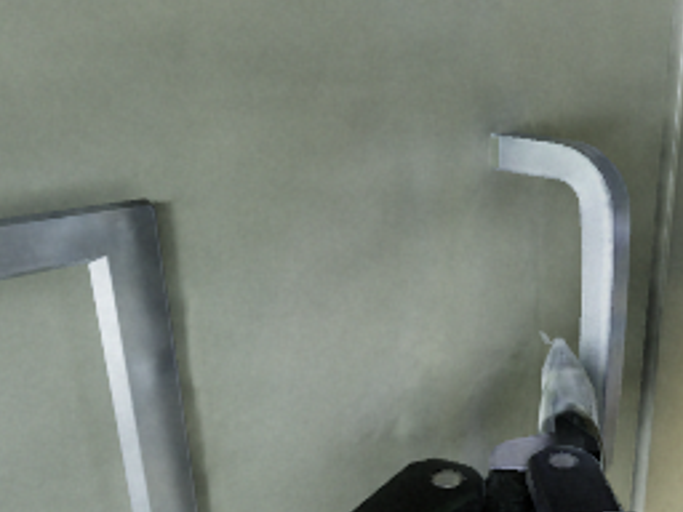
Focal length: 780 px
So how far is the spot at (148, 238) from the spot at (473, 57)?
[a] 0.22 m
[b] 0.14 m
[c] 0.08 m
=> c
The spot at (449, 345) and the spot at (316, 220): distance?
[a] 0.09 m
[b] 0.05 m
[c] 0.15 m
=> b
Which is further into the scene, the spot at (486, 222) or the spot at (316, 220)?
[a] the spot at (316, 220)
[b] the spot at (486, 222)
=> b
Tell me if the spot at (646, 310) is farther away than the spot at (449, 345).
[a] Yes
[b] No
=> a
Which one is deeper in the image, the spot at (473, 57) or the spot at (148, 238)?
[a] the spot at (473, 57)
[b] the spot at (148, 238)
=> a
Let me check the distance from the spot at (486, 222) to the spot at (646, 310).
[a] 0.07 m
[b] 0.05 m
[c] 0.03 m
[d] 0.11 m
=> d
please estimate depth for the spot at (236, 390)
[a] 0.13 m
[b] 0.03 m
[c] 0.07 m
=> a
